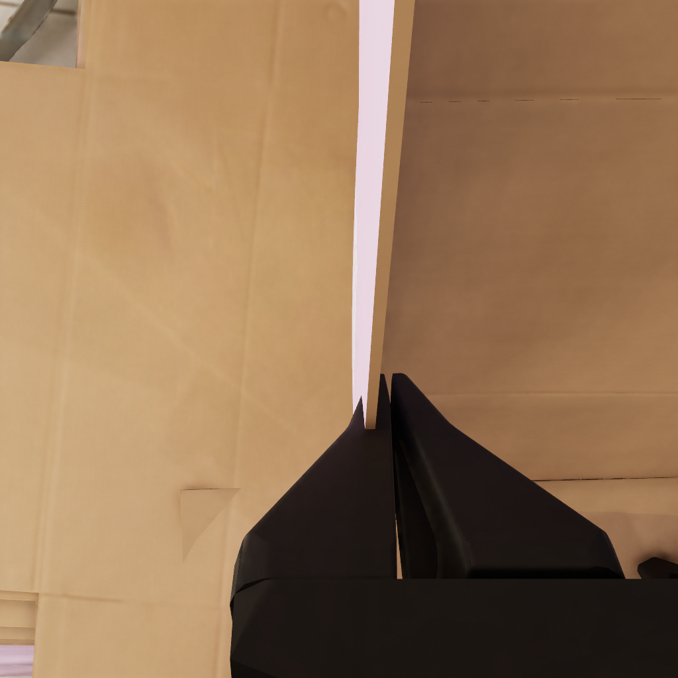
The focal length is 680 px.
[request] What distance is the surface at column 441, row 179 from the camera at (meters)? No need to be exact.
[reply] 0.20 meters
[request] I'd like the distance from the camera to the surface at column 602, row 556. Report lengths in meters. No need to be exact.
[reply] 0.08 meters
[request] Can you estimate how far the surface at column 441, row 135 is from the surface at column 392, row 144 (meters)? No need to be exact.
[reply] 0.13 meters
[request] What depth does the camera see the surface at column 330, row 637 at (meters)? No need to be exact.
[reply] 0.08 meters
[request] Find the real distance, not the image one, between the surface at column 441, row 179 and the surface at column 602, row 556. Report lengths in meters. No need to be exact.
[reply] 0.14 meters
